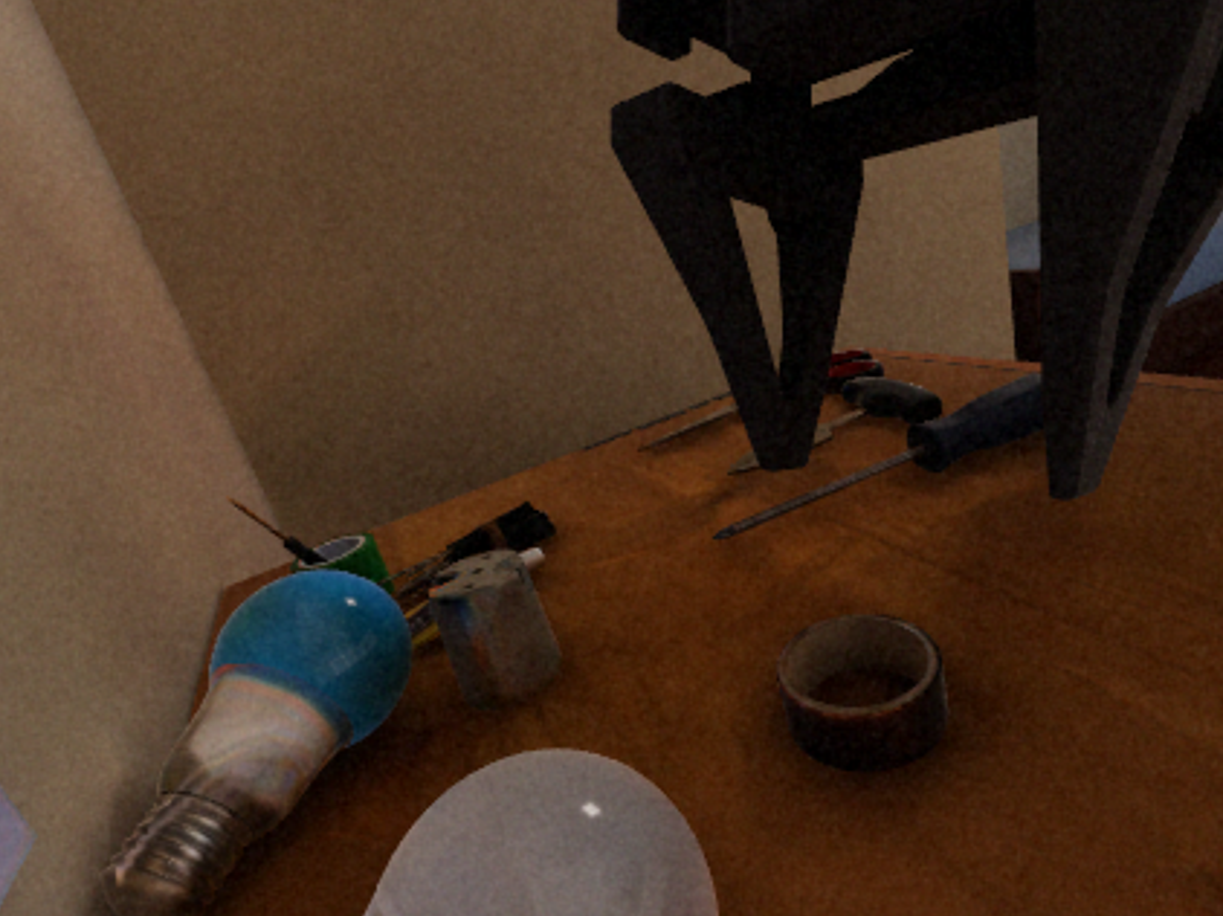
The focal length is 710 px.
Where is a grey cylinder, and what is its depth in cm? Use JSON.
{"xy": [502, 644], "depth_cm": 22.7}
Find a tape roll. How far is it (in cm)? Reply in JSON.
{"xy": [873, 726], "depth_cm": 16.8}
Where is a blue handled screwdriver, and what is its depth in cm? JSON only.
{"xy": [1004, 404], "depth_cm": 32.0}
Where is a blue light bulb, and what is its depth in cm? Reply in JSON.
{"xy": [317, 639], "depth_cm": 20.9}
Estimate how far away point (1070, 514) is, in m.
0.262
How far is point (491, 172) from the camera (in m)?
0.698
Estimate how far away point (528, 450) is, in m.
0.772
